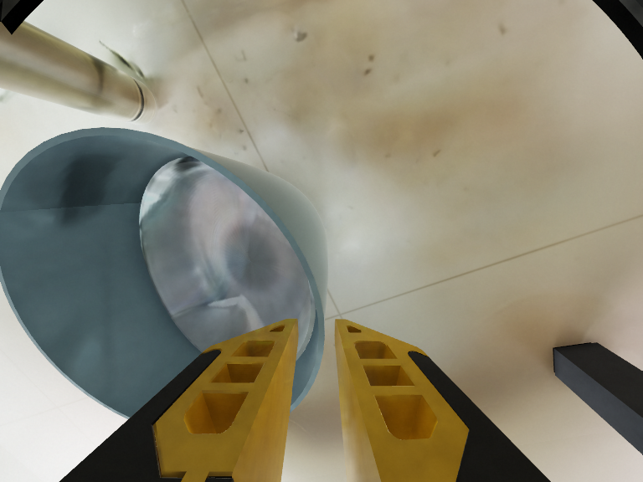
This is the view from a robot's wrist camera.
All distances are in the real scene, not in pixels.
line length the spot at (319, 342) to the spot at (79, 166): 15.1 cm
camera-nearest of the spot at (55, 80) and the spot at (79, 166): The spot at (79, 166)
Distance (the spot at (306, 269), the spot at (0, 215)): 15.0 cm
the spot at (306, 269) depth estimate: 8.4 cm
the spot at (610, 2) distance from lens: 0.9 cm
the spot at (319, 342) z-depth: 9.4 cm
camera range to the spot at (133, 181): 13.6 cm
